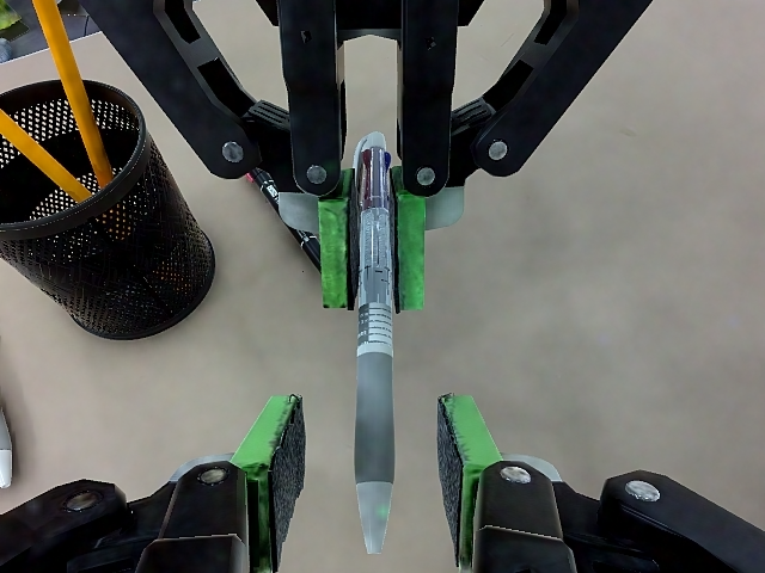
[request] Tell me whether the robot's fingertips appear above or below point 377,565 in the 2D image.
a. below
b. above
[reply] b
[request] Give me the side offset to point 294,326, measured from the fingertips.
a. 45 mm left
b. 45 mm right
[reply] a
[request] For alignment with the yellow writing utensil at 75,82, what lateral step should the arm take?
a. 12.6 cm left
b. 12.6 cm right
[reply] a
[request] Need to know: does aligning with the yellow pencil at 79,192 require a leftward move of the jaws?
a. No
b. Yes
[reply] b
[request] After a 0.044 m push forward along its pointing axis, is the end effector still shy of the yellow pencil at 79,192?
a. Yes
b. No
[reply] a
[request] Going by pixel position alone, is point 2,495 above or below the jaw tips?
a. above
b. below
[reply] b
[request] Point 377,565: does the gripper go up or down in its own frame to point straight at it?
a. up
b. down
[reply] b
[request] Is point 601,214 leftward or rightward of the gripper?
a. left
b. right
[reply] b
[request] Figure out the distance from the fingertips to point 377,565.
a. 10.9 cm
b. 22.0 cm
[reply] a
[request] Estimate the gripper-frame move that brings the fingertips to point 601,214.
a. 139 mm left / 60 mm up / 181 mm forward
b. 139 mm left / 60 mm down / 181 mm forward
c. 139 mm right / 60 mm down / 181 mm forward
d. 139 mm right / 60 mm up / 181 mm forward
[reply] d
